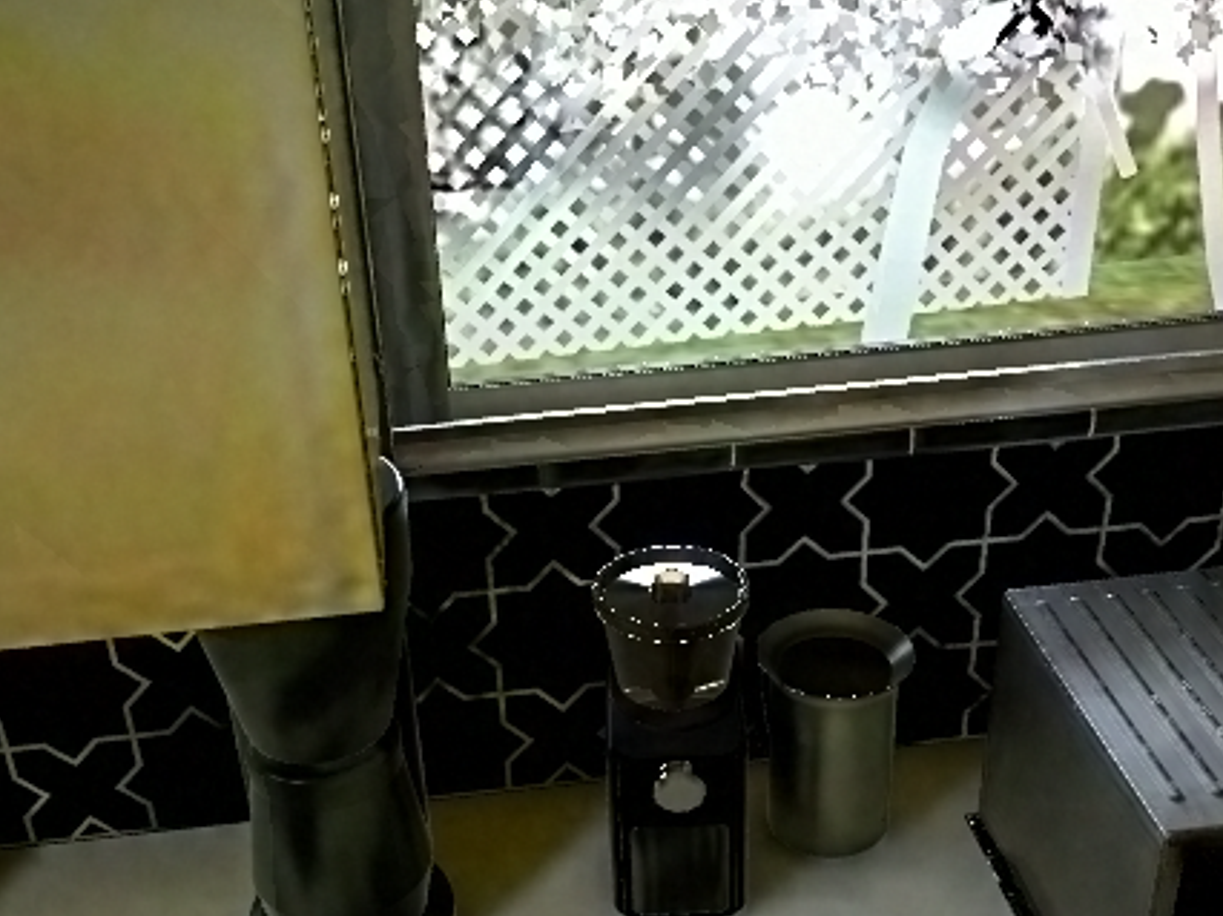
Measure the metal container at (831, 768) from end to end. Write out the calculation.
Actual size ≈ 21.1 cm
Opposite edges: (801, 852), (842, 609)
Size in the image = √((842 - 801)² + (852 - 609)²) = 246 px
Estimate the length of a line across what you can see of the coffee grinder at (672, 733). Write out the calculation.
Actual size ≈ 11.0 cm
Opposite edges: (605, 733), (746, 733)
Size in the image = 746 - 605 = 141 px
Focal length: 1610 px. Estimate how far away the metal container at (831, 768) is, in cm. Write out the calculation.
Distance = focal length × actual size / size in the image = 1610 × 21.1 / 246 = 138.1 cm
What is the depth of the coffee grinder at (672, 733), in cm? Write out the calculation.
Distance = focal length × actual size / size in the image = 1610 × 11.0 / 141 = 125.6 cm
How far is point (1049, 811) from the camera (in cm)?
121.4
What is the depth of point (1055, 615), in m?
1.229
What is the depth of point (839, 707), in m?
1.295
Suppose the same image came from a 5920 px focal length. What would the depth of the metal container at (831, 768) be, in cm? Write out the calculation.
Distance = focal length × actual size / size in the image = 5920 × 21.1 / 246 = 507.8 cm
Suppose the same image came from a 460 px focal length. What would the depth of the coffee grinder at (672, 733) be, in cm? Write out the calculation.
Distance = focal length × actual size / size in the image = 460 × 11.0 / 141 = 35.9 cm
